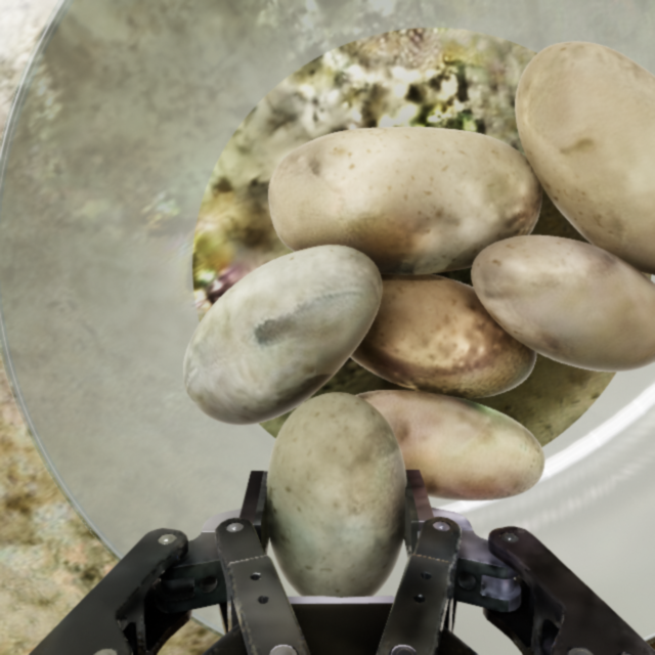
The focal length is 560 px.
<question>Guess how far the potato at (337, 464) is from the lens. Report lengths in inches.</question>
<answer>7.2</answer>
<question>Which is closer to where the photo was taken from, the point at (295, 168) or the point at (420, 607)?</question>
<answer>point at (420, 607)</answer>
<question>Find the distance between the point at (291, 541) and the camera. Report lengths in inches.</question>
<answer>7.5</answer>
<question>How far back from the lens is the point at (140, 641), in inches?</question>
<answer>5.8</answer>
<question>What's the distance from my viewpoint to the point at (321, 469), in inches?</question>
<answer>7.2</answer>
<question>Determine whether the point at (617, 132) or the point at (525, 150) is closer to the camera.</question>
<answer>point at (617, 132)</answer>
